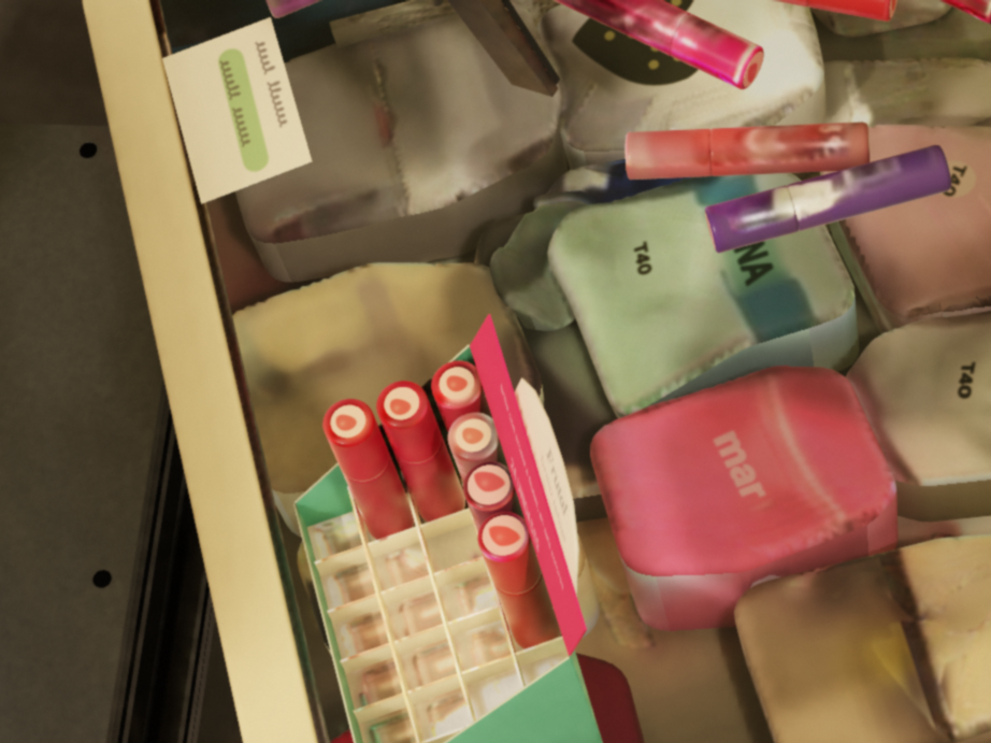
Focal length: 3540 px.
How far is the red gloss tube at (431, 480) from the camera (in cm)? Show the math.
True size ≈ 1.7 cm
Endpoints: (409, 489), (455, 471)
Size in pixels = √((455 - 409)² + (489 - 471)²) = 49 px
Distance = focal length · true size / size in pixels = 3540 · 1.7 / 49 = 122.8 cm
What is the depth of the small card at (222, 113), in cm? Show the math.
True size ≈ 4.3 cm
Endpoints: (180, 126), (292, 94)
Size in pixels = √((292 - 180)² + (126 - 94)²) = 116 px
Distance = focal length · true size / size in pixels = 3540 · 4.3 / 116 = 131.2 cm
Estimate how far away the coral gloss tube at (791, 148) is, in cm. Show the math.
True size ≈ 5.6 cm
Endpoints: (710, 152), (869, 145)
Size in pixels = √((869 - 710)² + (152 - 145)²) = 159 px
Distance = focal length · true size / size in pixels = 3540 · 5.6 / 159 = 124.7 cm
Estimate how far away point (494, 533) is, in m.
1.13
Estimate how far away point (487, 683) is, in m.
1.20
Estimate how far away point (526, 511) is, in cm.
112.0
